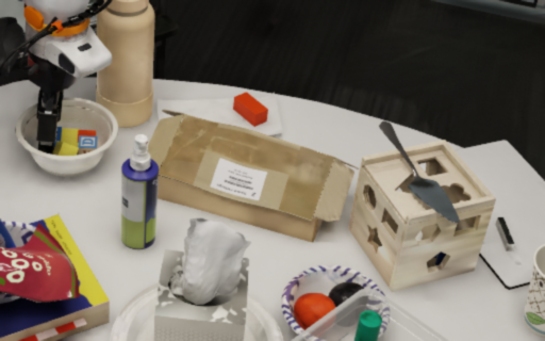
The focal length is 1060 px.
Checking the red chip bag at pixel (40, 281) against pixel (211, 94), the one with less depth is the red chip bag at pixel (40, 281).
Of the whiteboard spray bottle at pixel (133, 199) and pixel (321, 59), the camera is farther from pixel (321, 59).
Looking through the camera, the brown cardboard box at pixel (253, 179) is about 1.58 m away.
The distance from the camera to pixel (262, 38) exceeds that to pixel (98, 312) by 2.04 m.
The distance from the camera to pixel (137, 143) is 1.42 m.
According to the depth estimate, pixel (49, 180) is 1.63 m from the camera.
